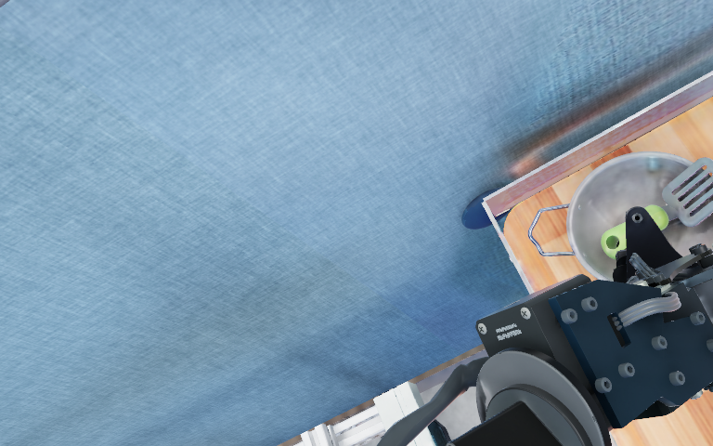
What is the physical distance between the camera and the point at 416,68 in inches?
17.16

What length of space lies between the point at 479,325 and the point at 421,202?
34.6 centimetres

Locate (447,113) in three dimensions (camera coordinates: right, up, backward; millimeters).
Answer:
(65, 78, -485)

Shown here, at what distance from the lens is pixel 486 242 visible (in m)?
0.68

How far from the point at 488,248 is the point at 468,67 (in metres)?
0.28

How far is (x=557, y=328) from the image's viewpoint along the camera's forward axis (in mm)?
211

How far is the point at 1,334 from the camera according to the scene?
530 millimetres

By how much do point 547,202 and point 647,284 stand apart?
0.25 m

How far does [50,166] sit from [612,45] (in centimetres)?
38.4

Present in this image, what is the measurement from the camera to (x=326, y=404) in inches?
36.20

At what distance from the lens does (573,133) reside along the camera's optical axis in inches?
22.08

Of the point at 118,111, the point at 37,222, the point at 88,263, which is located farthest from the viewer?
the point at 88,263

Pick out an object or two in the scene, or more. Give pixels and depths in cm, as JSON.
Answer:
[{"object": "spatula", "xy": [680, 211], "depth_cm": 43.8}]

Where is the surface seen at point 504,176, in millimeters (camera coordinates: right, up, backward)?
(127, 40, -581)

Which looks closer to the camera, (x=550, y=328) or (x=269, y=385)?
(x=550, y=328)

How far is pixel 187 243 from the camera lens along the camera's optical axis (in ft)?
1.68

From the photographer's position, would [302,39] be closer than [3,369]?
Yes

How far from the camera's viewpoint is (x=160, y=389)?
2.322ft
